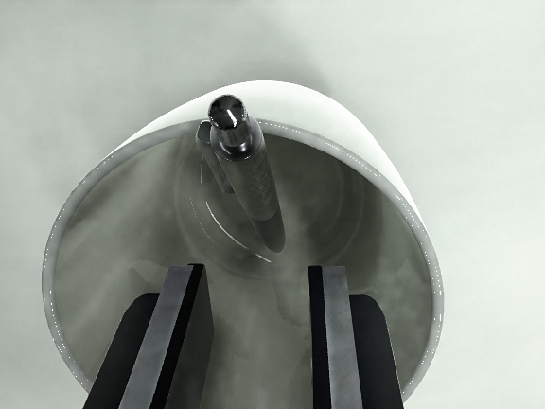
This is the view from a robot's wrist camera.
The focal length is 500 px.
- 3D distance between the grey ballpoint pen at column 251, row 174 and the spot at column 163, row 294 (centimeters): 2.7
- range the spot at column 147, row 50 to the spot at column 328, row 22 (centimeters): 6.8
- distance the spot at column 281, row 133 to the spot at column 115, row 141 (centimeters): 12.4
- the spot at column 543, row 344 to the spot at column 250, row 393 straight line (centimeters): 15.3
